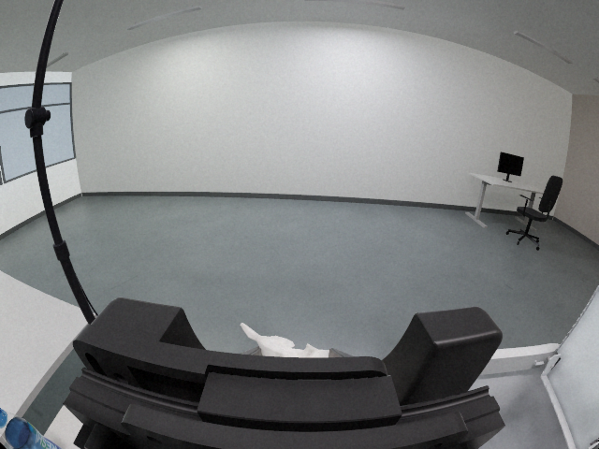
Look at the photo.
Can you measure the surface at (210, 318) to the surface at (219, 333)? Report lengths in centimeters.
roughly 17.2 cm
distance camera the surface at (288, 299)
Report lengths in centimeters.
I'd estimate 193.9 cm.
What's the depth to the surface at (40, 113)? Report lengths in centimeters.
28.5 cm or so.
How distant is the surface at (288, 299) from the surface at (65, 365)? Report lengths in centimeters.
I get 176.7 cm.
